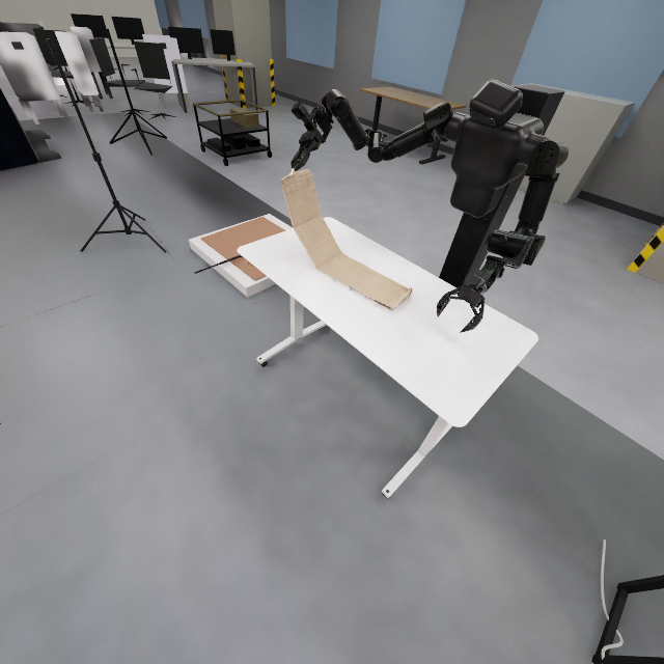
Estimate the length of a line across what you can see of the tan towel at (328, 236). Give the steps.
Physical span ≈ 68.2 cm
Edge pixels: (281, 182), (392, 310)
Apparent span = √((392 − 281)² + (310 − 182)²) = 169 px
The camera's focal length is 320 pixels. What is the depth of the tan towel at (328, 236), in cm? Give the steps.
Depth = focal length × physical span ÷ apparent span = 320 × 68.2 ÷ 169 = 129.1 cm
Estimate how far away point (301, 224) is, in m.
1.379
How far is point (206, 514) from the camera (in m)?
1.398
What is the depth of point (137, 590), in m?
1.203
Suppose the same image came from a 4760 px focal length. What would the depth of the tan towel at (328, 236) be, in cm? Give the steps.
Depth = focal length × physical span ÷ apparent span = 4760 × 68.2 ÷ 169 = 1920.9 cm
